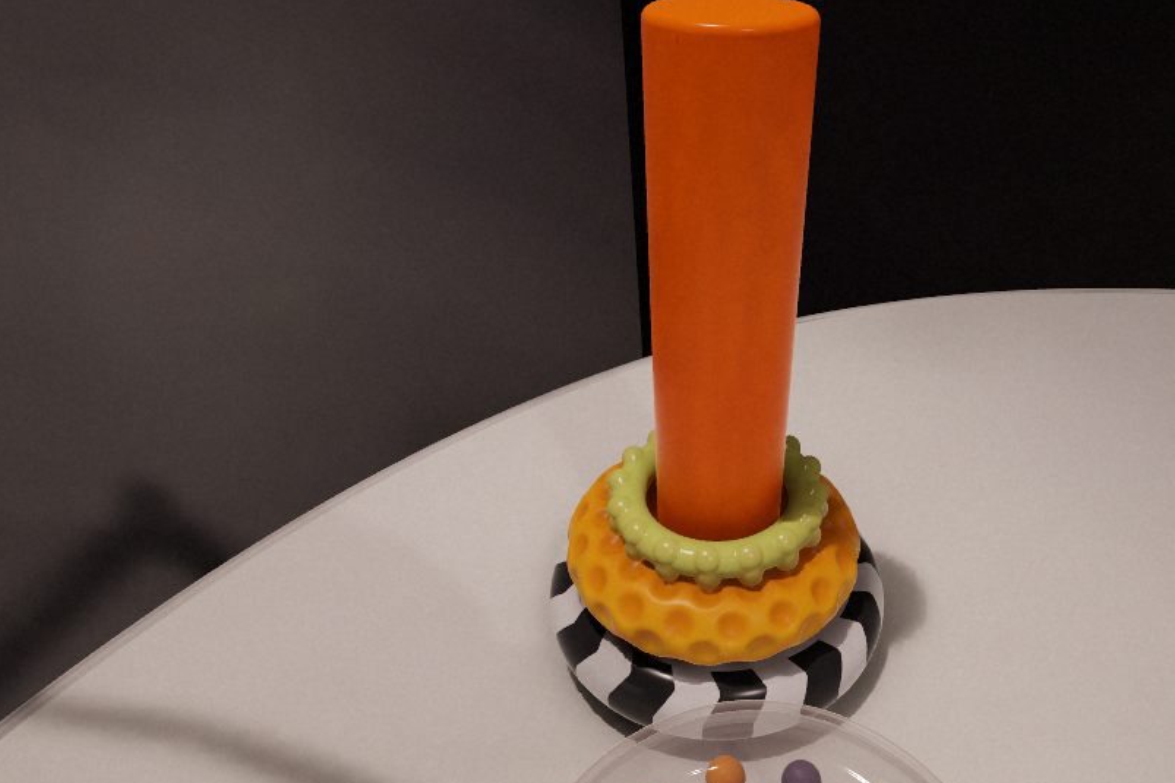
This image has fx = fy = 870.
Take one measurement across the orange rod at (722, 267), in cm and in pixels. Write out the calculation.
Real size ≈ 3.7 cm
Edge pixels: (650, 267), (800, 267)
Apparent size = 800 - 650 = 150 px
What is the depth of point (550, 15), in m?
1.591
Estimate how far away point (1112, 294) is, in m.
0.488
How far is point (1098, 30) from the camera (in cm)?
106.7
